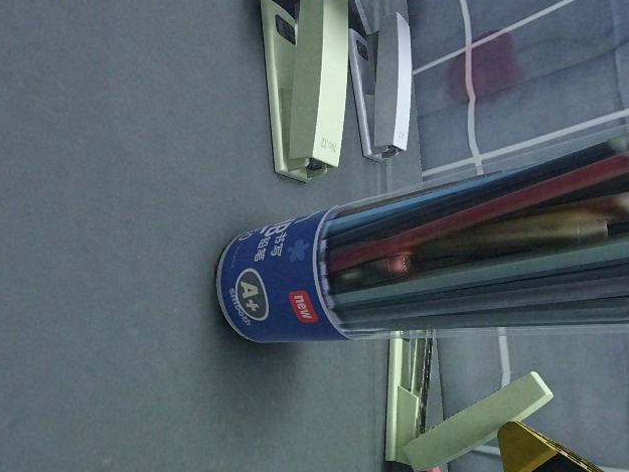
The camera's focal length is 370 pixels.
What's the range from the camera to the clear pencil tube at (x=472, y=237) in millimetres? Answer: 110mm
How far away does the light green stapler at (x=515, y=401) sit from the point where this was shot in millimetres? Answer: 242mm
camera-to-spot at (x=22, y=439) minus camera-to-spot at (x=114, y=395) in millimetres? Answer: -23mm
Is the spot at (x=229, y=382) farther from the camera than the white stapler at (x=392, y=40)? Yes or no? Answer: no
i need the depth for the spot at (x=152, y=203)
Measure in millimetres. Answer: 172mm
